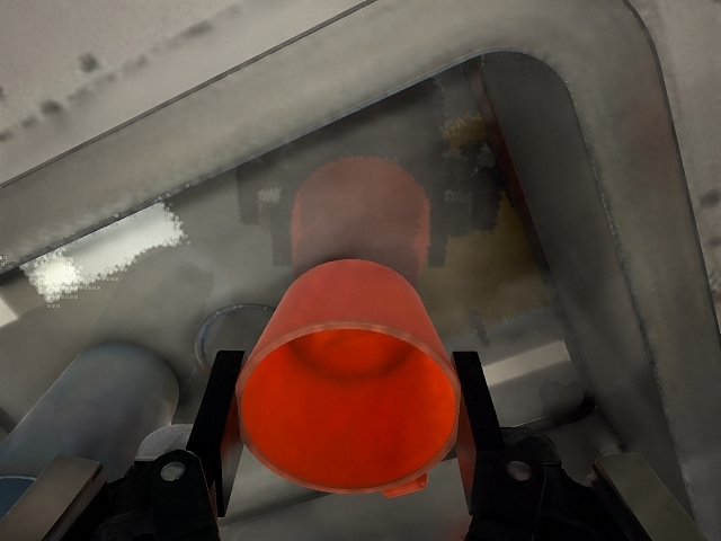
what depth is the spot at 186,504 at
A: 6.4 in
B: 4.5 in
B
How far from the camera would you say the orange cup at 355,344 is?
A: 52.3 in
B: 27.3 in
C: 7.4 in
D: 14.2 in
C
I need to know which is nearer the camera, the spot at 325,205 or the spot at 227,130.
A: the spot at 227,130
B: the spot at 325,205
A
